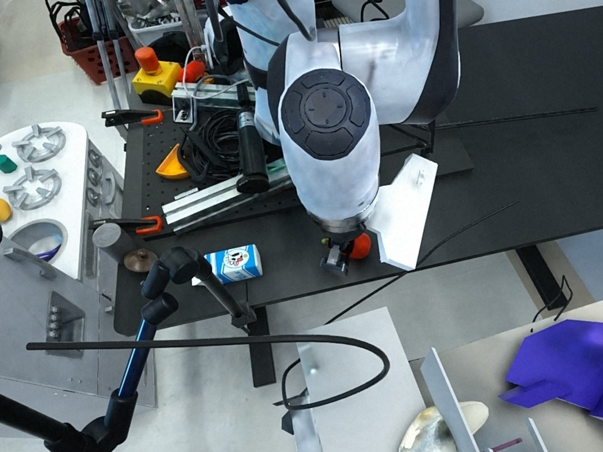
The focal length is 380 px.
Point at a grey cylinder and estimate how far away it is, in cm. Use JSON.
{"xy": [104, 235], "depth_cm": 59.1}
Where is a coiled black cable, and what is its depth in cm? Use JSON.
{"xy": [234, 168], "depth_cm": 68.1}
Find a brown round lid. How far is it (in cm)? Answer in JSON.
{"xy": [136, 258], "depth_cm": 60.6}
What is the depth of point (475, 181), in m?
0.711
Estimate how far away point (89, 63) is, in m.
1.828
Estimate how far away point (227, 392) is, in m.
1.191
